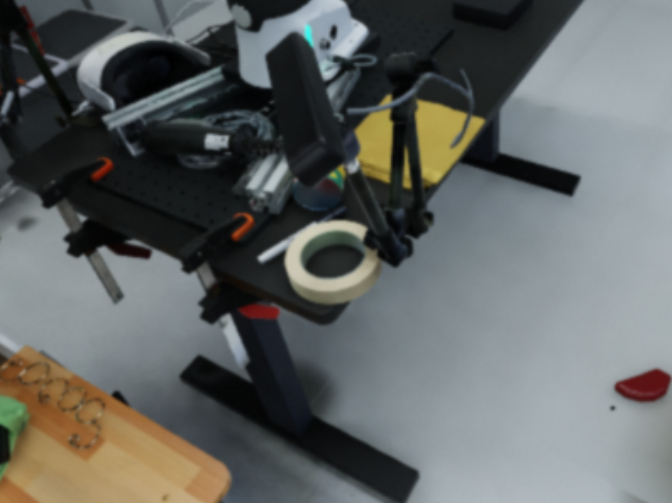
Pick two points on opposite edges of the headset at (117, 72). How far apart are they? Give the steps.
Real size ≈ 18.1 cm
Edges: (79, 89), (185, 43)
Apparent size = sqrt((185 - 79)^2 + (89 - 43)^2) = 116 px
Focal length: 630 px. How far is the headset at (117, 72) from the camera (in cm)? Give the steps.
Depth = focal length * real size / apparent size = 630 * 18.1 / 116 = 98.3 cm
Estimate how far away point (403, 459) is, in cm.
133.2
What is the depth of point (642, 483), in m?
1.267
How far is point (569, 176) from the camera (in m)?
1.874
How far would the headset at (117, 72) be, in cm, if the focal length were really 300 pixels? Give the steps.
Depth = focal length * real size / apparent size = 300 * 18.1 / 116 = 46.8 cm
